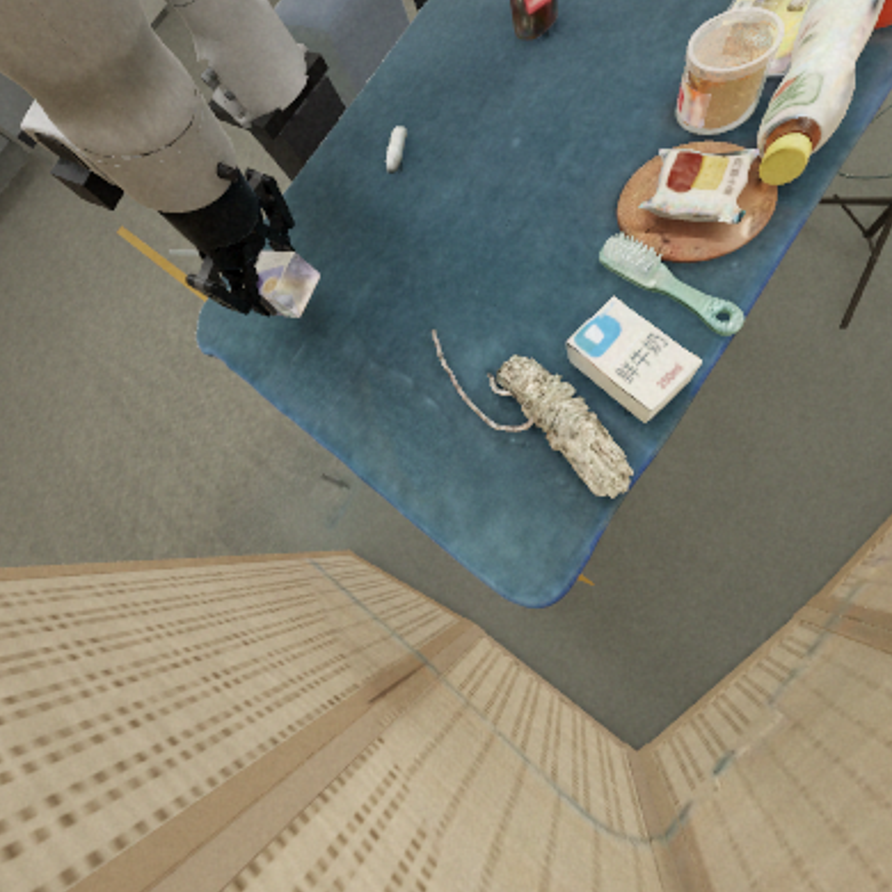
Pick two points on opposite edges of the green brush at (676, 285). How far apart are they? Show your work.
Real size ≈ 16.5 cm
Endpoints: (606, 244), (742, 324)
Size in pixels = √((742 - 606)² + (324 - 244)²) = 158 px
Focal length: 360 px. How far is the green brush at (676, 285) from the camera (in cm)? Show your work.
Depth = focal length × real size / size in pixels = 360 × 16.5 / 158 = 37.6 cm
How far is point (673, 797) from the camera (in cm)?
68.7
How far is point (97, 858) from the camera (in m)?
0.260
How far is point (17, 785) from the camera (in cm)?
27.9
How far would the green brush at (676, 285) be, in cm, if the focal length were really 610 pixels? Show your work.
Depth = focal length × real size / size in pixels = 610 × 16.5 / 158 = 63.7 cm
